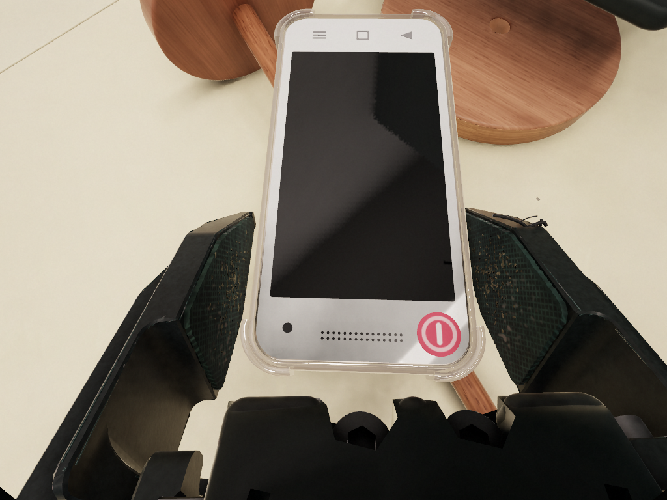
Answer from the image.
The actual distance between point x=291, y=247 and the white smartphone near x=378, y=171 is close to four centimetres.
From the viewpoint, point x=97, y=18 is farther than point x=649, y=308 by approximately five centimetres.
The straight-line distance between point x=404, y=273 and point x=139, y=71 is twenty-two centimetres.
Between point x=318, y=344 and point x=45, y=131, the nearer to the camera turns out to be point x=318, y=344.
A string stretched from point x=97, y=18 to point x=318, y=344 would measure twenty-seven centimetres.
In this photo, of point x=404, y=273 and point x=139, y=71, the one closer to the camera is point x=404, y=273.
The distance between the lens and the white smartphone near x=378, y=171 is eleven centimetres.
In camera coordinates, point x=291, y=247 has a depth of ten centimetres.
